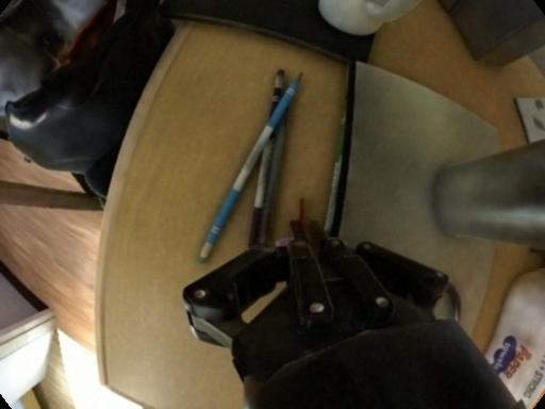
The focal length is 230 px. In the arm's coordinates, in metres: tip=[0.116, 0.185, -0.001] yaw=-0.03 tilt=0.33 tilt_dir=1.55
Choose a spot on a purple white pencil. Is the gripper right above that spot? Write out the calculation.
Purple white pencil: pixel (252, 234)
Where the gripper would land: (300, 228)
Gap right in the image ≈ -0.040 m
Gap up in the image ≈ -0.005 m
Image right, in the arm's axes = (cos(yaw), sin(yaw)) = (cos(-0.03), sin(-0.03)) = (1.000, -0.030)
Image up, in the arm's axes = (-sin(yaw), cos(yaw)) = (0.030, 1.000)
Move = gap right × image right + gap up × image up = -0.040 × (1.000, -0.030) + (-0.005) × (0.030, 1.000) = (-0.040, -0.004) m
Goal = tip + move = (0.116, 0.185) + (-0.040, -0.004) = (0.076, 0.181) m
Length of the move = √((-0.040)² + (-0.004)²) = 0.040 m
Lined up (within 0.02 m)? 0.040 ≥ 0.02, so no
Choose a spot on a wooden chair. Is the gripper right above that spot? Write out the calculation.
Wooden chair: pixel (18, 196)
Where the gripper would land: (300, 228)
Gap right in the image ≈ -0.429 m
Gap up in the image ≈ 0.022 m
Image right, in the arm's axes = (cos(yaw), sin(yaw)) = (cos(-0.03), sin(-0.03)) = (1.000, -0.030)
Image up, in the arm's axes = (-sin(yaw), cos(yaw)) = (0.030, 1.000)
Move = gap right × image right + gap up × image up = -0.429 × (1.000, -0.030) + 0.022 × (0.030, 1.000) = (-0.428, 0.035) m
Goal = tip + move = (0.116, 0.185) + (-0.428, 0.035) = (-0.312, 0.220) m
Length of the move = √((-0.428)² + 0.035²) = 0.429 m
Lined up (within 0.02 m)? 0.429 ≥ 0.02, so no
